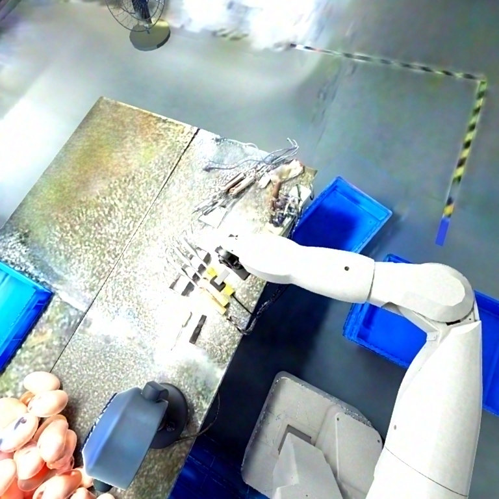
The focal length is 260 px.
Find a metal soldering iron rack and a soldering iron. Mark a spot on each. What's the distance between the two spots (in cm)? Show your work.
Metal soldering iron rack: pixel (180, 286), depth ~ 96.9 cm
Soldering iron: pixel (223, 301), depth ~ 91.1 cm
Gap in the image plane ~ 17.7 cm
Depth gap = 96.9 - 91.1 = 5.8 cm
Total distance = sqrt(gap in the image plane**2 + depth gap**2) = sqrt(17.7**2 + 5.8**2) = 18.6 cm
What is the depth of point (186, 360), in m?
0.89
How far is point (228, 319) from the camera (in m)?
0.88
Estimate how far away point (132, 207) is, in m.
1.09
